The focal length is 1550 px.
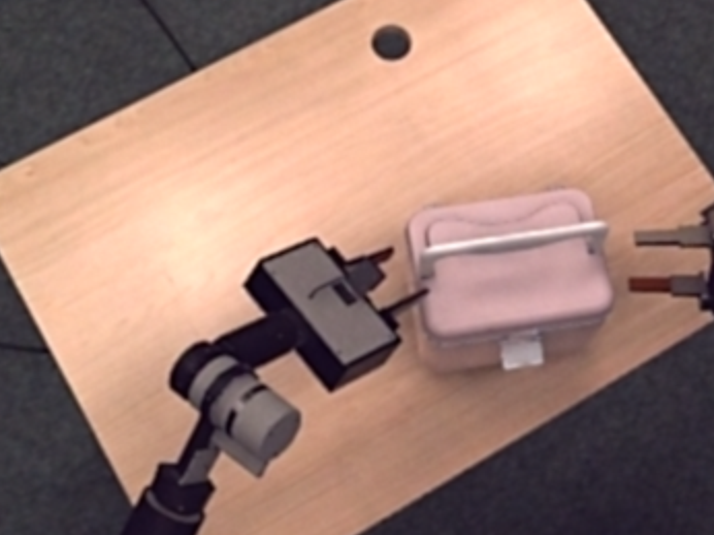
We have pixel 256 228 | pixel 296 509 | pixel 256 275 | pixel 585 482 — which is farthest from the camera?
pixel 585 482

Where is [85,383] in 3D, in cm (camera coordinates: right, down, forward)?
(-31.0, 13.2, 181.0)

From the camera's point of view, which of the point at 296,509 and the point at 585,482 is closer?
the point at 296,509

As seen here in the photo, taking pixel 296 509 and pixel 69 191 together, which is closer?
pixel 296 509

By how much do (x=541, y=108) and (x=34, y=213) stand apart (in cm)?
63.3

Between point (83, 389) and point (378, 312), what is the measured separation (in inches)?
17.03

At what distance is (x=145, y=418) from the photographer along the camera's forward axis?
179.6 cm

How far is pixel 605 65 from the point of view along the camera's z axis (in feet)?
6.389

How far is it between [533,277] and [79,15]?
127.6cm

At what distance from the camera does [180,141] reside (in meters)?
1.913

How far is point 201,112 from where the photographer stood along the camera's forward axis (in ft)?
6.319

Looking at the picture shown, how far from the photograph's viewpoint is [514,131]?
1916mm

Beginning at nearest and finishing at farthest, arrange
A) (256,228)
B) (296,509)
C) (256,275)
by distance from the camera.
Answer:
(256,275) < (296,509) < (256,228)

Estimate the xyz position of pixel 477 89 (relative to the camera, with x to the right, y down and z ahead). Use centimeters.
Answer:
(15.2, -22.3, 193.6)

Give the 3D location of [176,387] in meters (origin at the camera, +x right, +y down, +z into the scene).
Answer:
(-0.161, 0.107, 1.408)

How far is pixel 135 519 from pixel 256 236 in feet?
1.728

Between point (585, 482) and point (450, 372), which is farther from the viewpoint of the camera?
point (585, 482)

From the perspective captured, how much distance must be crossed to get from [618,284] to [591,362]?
10.5 centimetres

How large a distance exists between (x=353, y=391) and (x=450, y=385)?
0.370 feet

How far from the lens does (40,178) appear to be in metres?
1.897

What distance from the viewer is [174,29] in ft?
8.754

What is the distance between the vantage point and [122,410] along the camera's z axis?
179.9 cm

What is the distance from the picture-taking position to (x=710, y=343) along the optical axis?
247.3 cm
